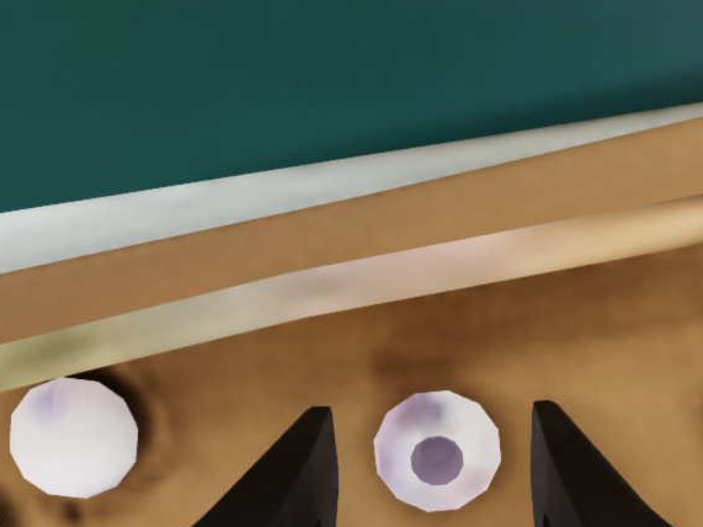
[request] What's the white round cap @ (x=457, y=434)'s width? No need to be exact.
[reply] 2 cm
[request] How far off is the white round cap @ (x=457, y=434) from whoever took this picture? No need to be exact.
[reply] 12 cm
